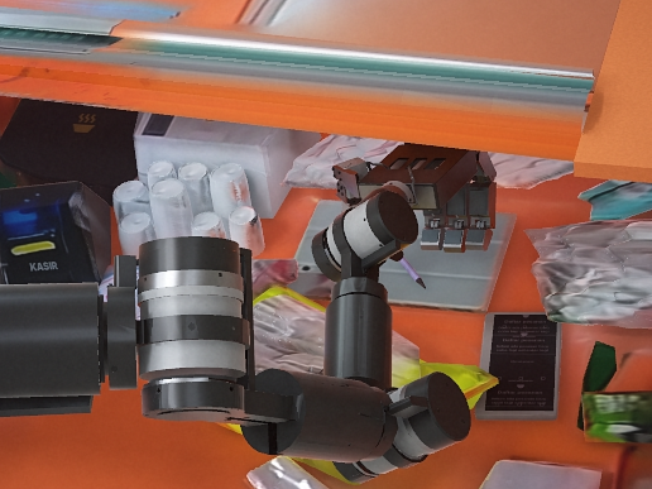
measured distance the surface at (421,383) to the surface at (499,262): 2ft
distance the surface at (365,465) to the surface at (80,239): 2ft
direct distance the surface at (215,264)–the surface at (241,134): 3ft
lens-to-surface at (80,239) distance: 9ft
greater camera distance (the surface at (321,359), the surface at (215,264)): The surface at (321,359)
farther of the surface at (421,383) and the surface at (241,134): The surface at (241,134)
